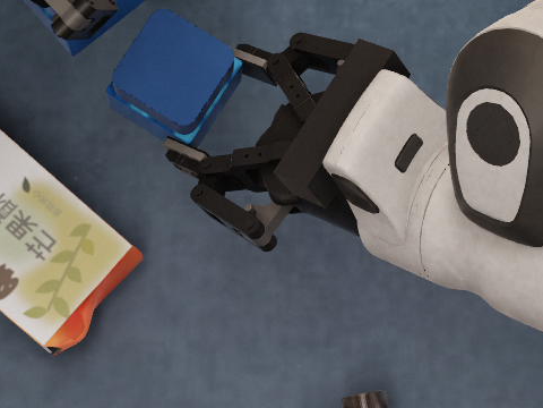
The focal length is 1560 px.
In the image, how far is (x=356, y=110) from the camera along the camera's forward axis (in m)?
0.829

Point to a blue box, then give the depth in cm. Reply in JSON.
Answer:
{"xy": [186, 90], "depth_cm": 95.8}

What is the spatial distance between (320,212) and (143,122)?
0.497ft

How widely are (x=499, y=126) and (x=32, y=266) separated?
0.392 metres

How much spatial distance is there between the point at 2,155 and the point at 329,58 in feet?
0.790

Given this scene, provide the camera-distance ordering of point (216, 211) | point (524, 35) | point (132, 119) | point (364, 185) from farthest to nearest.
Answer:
point (132, 119) → point (216, 211) → point (364, 185) → point (524, 35)

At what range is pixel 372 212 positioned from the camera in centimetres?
84.4

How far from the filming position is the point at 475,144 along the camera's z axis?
0.774 metres

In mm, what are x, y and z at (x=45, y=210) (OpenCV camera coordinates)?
(-151, 4, 1042)

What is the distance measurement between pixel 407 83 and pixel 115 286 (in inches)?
13.04

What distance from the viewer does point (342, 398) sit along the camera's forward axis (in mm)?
1038

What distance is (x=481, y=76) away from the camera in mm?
761

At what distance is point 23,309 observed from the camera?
3.374ft

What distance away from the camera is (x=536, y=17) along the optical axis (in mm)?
767

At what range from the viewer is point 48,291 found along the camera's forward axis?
1.031 metres

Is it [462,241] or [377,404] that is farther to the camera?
[377,404]

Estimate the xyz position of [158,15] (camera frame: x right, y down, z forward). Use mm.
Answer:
(-70, -117, 967)
